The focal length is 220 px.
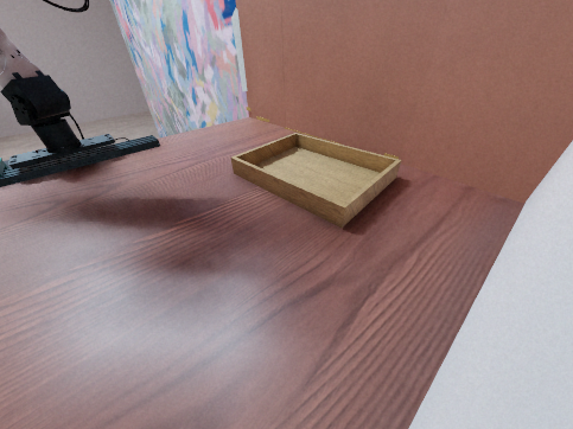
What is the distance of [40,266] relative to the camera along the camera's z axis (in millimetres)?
291

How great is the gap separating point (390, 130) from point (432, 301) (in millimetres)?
387

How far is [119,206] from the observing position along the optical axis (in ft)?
1.30

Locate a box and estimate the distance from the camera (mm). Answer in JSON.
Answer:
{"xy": [330, 183], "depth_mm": 440}

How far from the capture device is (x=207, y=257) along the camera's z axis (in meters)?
0.30

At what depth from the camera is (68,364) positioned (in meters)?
0.20

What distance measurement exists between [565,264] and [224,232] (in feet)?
1.05

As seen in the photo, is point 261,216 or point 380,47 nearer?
point 261,216

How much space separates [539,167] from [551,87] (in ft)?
0.38

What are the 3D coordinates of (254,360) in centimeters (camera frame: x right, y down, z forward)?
(-2.9, 13.2, 20.2)

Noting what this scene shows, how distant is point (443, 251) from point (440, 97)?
0.29 m

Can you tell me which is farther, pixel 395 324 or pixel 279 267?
pixel 279 267

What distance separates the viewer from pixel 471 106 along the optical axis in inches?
14.92

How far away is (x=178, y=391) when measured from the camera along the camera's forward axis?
0.18 m

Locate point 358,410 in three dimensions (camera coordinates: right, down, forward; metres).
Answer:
(0.055, 0.151, 0.175)

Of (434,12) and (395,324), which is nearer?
(395,324)

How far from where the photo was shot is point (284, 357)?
20.4cm

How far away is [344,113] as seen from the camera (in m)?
0.56
